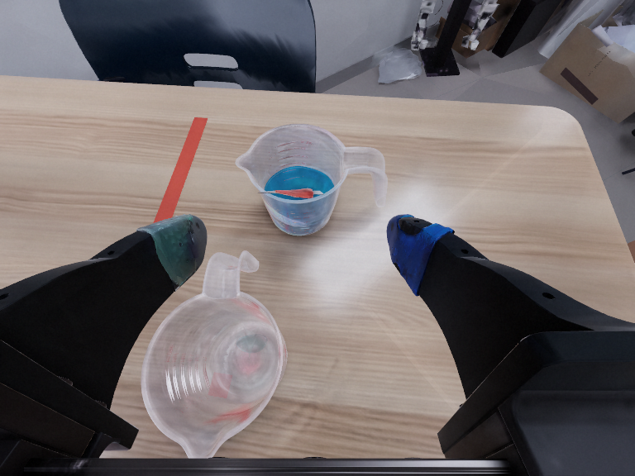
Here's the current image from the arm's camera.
<question>what is distance of the point at (261, 200) to the camera
A rough figure will do.</question>
<answer>13 inches</answer>
<question>From this vantage point, how far off is the clear beaker at (302, 153)? A rough figure will do.</question>
<answer>11 inches</answer>
<question>The point at (282, 34) closer than 10 inches to the lens? True or false?</question>
<answer>false</answer>
<question>Would you say the point at (426, 116) lies more than 35 inches from where the camera is? True or false?</question>
<answer>false</answer>
<question>Give me the depth of the point at (513, 115). A rough figure will do.</question>
<answer>15 inches</answer>
<question>So how far is the point at (385, 353) from the clear beaker at (302, 153)? A rough figure will do.</question>
<answer>9 inches</answer>
<question>Work out whether the point at (94, 37) or the point at (385, 353) is the more distant one.</question>
<answer>the point at (94, 37)</answer>
<question>Say the depth of the point at (437, 272). A rough figure will do.</question>
<answer>4 inches</answer>
